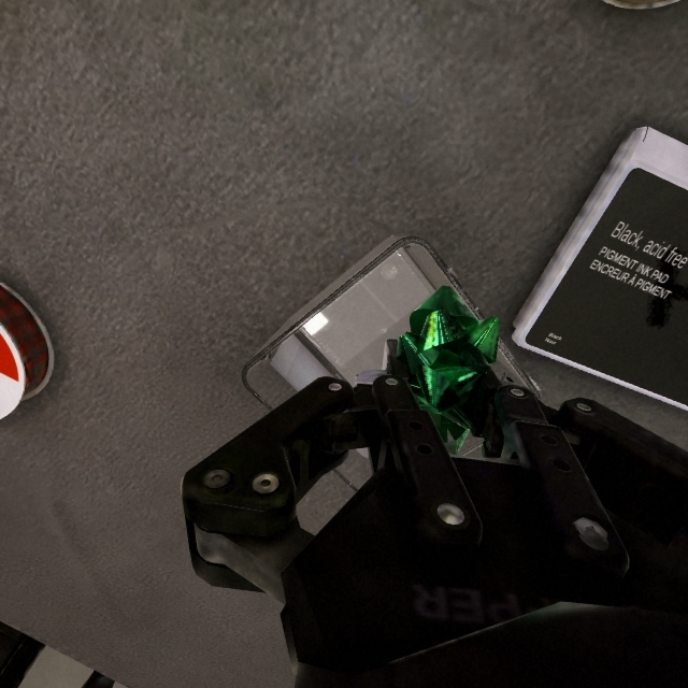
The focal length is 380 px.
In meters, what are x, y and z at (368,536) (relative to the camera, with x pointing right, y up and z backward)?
(0.005, -0.037, -0.072)

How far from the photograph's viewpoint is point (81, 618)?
14.60 inches

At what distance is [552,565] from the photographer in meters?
0.069

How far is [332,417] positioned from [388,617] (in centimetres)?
6.1

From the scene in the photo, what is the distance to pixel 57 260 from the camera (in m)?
0.230

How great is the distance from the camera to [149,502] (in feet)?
1.006

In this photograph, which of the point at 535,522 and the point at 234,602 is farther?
the point at 234,602

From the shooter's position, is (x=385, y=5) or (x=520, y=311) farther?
(x=520, y=311)

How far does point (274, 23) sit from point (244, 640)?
0.491 m

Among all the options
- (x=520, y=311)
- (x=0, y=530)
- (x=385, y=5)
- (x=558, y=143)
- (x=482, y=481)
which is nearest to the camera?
(x=482, y=481)

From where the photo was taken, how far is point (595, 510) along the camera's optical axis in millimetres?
74

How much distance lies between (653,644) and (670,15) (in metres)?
0.258

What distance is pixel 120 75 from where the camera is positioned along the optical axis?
0.628ft

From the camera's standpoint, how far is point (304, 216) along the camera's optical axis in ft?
0.705

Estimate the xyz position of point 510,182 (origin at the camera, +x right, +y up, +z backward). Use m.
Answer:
(0.090, 0.087, -0.205)

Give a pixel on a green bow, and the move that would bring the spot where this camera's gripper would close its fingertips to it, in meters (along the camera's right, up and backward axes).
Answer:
(436,395), offset (-0.005, -0.010, 0.037)

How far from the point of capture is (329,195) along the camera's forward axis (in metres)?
0.210

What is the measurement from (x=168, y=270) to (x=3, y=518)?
277 mm
